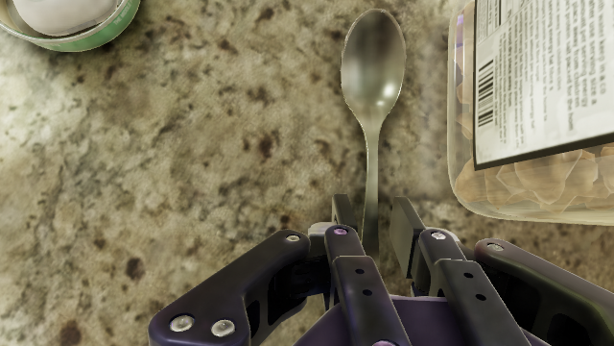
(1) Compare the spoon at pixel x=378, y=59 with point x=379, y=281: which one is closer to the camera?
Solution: Pretty sure it's point x=379, y=281.
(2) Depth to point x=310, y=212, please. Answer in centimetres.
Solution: Around 17.8 cm.
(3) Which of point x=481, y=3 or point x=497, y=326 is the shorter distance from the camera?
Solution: Point x=497, y=326 is nearer.
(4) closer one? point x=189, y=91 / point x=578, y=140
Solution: Looks like point x=578, y=140.
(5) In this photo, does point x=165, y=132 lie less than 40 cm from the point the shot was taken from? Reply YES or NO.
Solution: YES
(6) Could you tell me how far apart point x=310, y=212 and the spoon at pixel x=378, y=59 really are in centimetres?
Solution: Around 8.8 cm.
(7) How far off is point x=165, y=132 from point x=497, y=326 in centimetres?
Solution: Estimated: 16.2 cm.
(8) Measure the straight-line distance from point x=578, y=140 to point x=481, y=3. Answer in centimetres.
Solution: roughly 8.6 cm
